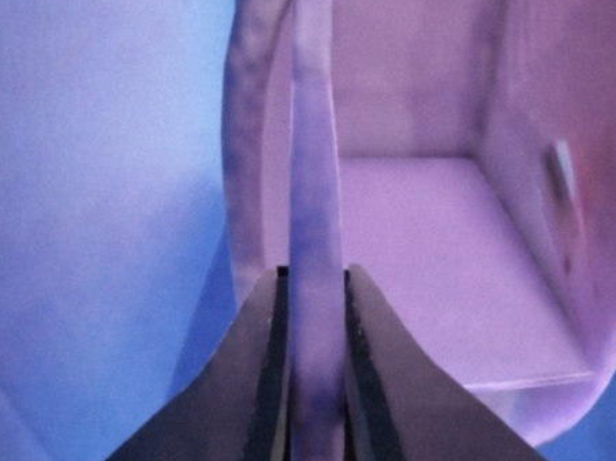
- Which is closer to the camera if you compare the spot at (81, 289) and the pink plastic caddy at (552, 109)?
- The spot at (81, 289) is closest.
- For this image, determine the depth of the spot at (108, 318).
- Looks like 15.1 centimetres.
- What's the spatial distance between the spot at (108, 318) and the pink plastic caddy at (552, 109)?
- I get 17.9 centimetres.
